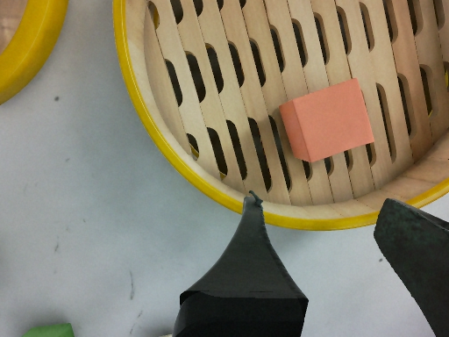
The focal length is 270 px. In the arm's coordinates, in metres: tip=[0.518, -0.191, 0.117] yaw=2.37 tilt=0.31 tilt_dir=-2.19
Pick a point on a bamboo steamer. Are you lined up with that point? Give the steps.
Bamboo steamer: at (318, 195)
Going straight down, the gripper lands at: (281, 180)
Gap right in the image ≈ 0.020 m
Gap up in the image ≈ -0.005 m
Image right, in the arm's axes = (cos(yaw), sin(yaw)) = (cos(2.37), sin(2.37)) = (-0.717, 0.697)
Image up, in the arm's axes = (-sin(yaw), cos(yaw)) = (-0.697, -0.717)
Move = gap right × image right + gap up × image up = 0.020 × (-0.717, 0.697) + (-0.005) × (-0.697, -0.717) = (-0.011, 0.018) m
Target = tip + move = (0.518, -0.191) + (-0.011, 0.018) = (0.507, -0.173) m
Distance to move = √((-0.011)² + 0.018²) = 0.021 m
Lined up (within 0.02 m)? 0.021 ≥ 0.02, so no
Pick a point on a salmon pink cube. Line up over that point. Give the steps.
Salmon pink cube: at (308, 119)
Going straight down, the gripper lands at: (281, 180)
Gap right in the image ≈ -0.001 m
Gap up in the image ≈ 0.042 m
Image right, in the arm's axes = (cos(yaw), sin(yaw)) = (cos(2.37), sin(2.37)) = (-0.717, 0.697)
Image up, in the arm's axes = (-sin(yaw), cos(yaw)) = (-0.697, -0.717)
Move = gap right × image right + gap up × image up = -0.001 × (-0.717, 0.697) + 0.042 × (-0.697, -0.717) = (-0.029, -0.031) m
Target = tip + move = (0.518, -0.191) + (-0.029, -0.031) = (0.489, -0.222) m
Distance to move = √((-0.029)² + (-0.031)²) = 0.042 m
Already lined up (within 0.02 m)? 0.042 ≥ 0.02, so no
